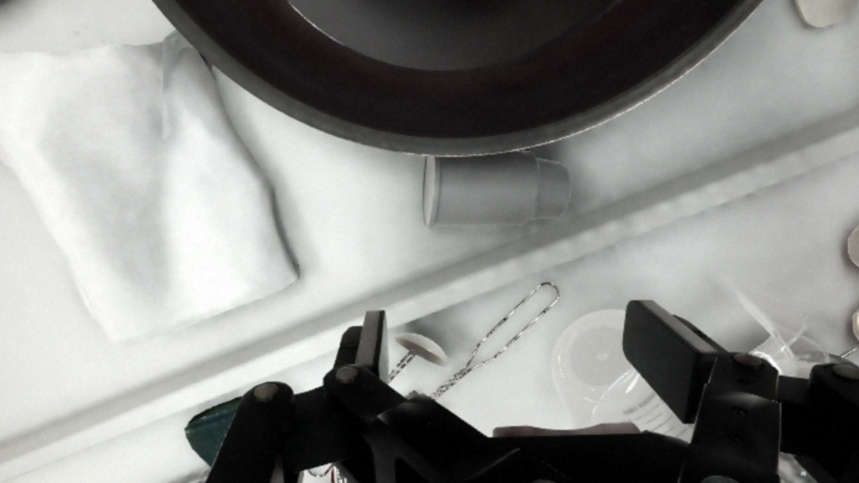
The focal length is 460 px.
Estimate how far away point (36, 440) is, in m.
0.291
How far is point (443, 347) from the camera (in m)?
0.288
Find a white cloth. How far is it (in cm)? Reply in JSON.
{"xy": [176, 248], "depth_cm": 24.0}
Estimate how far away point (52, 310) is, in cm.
28.4
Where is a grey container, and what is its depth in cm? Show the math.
Position in the image: (450, 184)
Edge pixels: (422, 192), (571, 186)
Size in pixels = √((571 - 422)² + (192 - 186)²) = 149 px
Physical size ≈ 7.4 cm
Distance from the camera = focal length × physical size / size in pixels = 460 × 7.4 / 149 = 22.8 cm
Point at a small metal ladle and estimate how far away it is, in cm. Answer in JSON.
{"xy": [423, 345], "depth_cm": 25.6}
